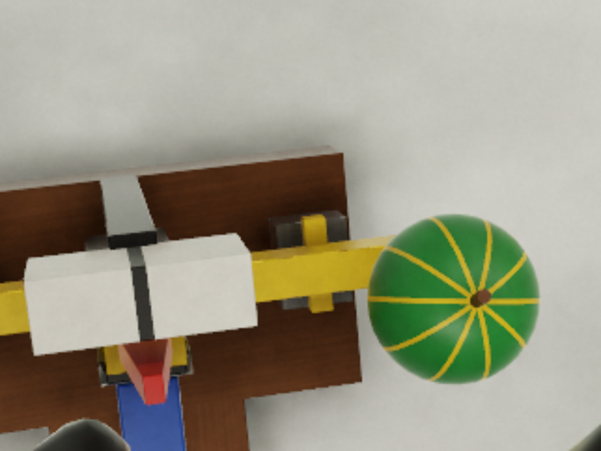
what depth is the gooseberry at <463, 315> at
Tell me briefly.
Somewhere near 27.3 centimeters.
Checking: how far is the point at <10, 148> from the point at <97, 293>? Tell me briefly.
Around 12.7 centimeters, point to point.
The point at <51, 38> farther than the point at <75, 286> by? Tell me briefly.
11.2 centimeters more distance.
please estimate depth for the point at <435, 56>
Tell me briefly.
Depth: 37.4 centimeters.
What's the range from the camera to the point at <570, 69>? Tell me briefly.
About 38.2 centimeters.
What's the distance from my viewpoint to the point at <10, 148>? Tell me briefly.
It's roughly 35.7 centimeters from the lens.
